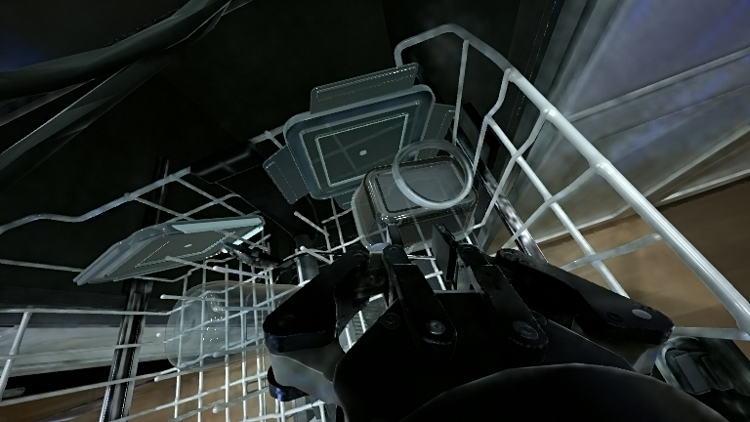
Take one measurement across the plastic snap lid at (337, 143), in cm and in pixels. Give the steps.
Physical size ≈ 17.2 cm
Endpoints: (277, 187), (420, 84)
Size in pixels = √((420 − 277)² + (187 − 84)²) = 176 px
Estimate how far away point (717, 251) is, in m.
0.689
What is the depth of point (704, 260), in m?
0.096
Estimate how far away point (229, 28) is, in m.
0.562
